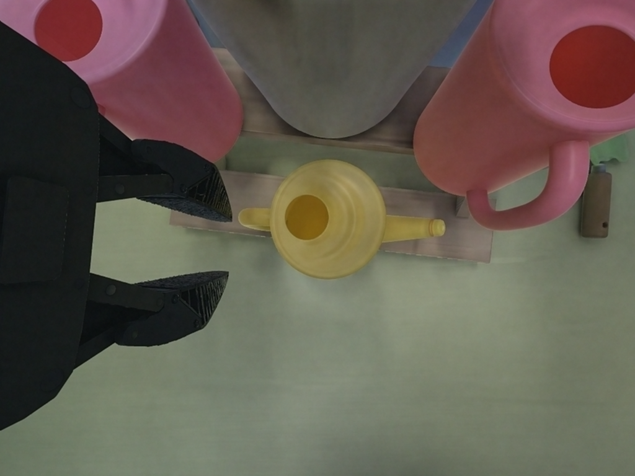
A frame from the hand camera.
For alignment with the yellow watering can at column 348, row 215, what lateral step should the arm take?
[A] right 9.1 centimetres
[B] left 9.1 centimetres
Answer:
A
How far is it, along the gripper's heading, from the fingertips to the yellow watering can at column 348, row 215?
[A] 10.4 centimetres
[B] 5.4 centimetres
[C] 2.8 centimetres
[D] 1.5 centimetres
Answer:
C
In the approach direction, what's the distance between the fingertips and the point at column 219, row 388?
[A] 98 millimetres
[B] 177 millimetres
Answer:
B
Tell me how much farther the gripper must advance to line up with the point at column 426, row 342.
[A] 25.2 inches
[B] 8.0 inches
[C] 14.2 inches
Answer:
B
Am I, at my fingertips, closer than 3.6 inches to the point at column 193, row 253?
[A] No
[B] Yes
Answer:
A
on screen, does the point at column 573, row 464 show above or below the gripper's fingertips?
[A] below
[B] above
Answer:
A
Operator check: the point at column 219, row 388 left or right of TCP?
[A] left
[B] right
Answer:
A
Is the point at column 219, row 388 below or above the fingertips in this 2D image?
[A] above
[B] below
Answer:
B
